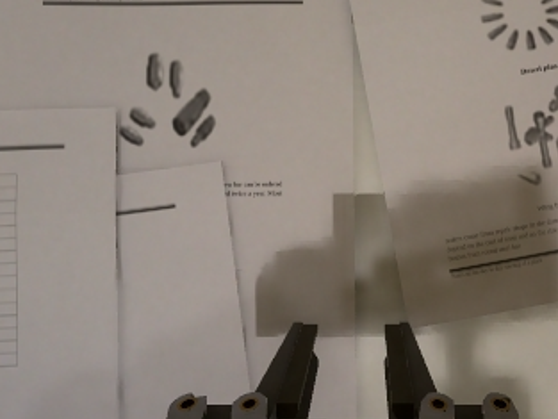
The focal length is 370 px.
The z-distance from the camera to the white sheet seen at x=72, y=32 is 0.242 m.
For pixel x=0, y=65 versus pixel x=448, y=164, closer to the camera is pixel x=448, y=164.
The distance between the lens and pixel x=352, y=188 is 0.210 m.
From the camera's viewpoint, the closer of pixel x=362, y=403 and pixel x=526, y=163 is pixel x=526, y=163.
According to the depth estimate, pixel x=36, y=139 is 0.247 m from the camera.
